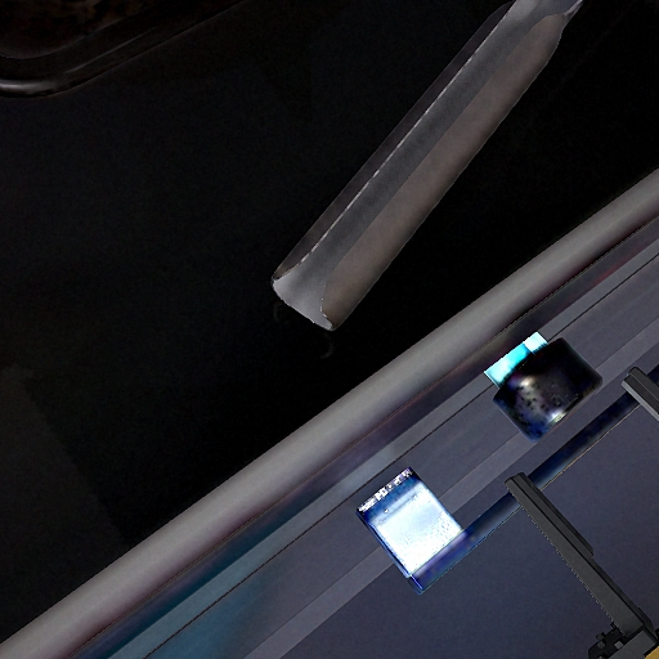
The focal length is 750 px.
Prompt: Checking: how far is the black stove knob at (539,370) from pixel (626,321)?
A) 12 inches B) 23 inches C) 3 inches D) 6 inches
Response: A) 12 inches

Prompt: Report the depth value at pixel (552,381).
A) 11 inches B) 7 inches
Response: A) 11 inches

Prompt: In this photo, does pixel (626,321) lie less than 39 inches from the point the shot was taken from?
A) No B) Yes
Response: B) Yes

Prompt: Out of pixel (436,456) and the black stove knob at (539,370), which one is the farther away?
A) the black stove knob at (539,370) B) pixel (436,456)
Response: B) pixel (436,456)

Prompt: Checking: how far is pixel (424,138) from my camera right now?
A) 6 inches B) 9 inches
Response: B) 9 inches

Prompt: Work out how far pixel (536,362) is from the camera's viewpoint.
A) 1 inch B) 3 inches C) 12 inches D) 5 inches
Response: C) 12 inches

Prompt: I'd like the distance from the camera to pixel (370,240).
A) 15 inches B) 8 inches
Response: B) 8 inches

